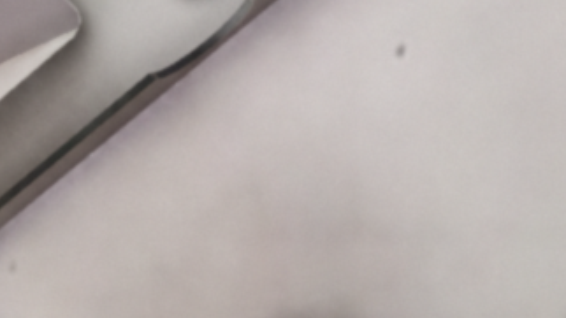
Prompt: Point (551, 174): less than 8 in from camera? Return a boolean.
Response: true

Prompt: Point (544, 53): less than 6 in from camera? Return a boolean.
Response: true

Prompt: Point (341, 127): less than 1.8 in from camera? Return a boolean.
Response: false

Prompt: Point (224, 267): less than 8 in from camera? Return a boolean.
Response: true

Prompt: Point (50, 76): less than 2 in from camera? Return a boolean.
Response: false

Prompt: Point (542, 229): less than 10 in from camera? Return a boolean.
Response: true

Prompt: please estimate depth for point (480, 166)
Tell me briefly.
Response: It's roughly 4.3 in from the lens.

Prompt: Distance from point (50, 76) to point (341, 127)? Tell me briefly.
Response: It's about 2.4 in.

